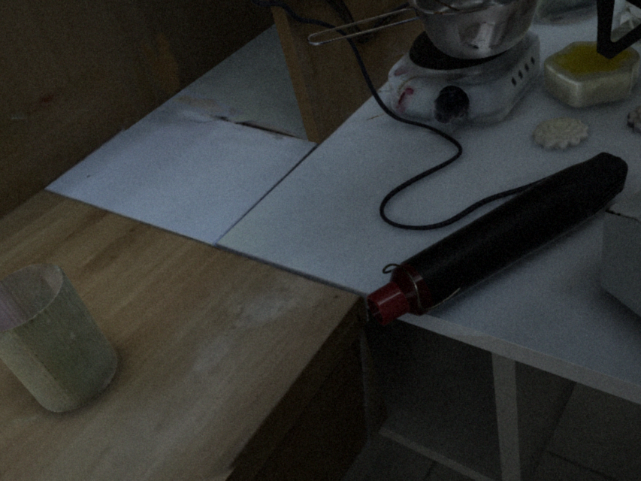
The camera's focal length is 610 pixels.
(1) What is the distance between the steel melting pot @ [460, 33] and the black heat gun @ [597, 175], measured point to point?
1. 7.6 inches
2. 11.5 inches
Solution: 1
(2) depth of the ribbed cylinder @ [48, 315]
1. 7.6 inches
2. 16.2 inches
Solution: 2
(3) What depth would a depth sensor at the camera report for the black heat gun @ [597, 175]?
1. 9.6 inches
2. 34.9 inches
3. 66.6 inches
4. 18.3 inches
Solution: 4
